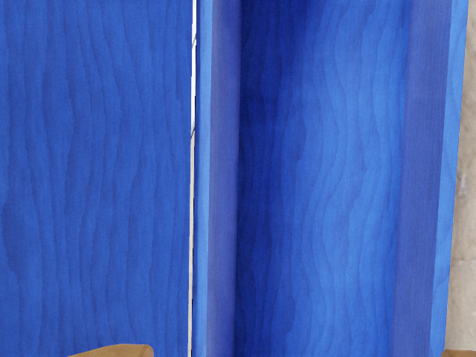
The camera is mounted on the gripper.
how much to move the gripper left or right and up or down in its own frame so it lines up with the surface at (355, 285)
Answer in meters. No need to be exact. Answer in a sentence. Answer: It's 0.02 metres to the right and 0.08 metres down in the gripper's frame.
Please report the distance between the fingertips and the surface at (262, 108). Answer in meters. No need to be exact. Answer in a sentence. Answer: Distance from the claw tips to the surface at (262, 108) is estimated at 0.15 metres.
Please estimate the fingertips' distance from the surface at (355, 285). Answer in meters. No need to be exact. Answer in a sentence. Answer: The distance separating the surface at (355, 285) from the fingertips is 0.15 metres.
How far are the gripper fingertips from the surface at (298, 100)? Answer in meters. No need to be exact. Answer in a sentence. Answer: The surface at (298, 100) is located 0.15 metres from the end effector's fingertips.
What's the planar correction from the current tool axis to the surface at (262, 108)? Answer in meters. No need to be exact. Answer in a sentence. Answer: The gripper should go 0.01 metres to the left and 0.02 metres down.
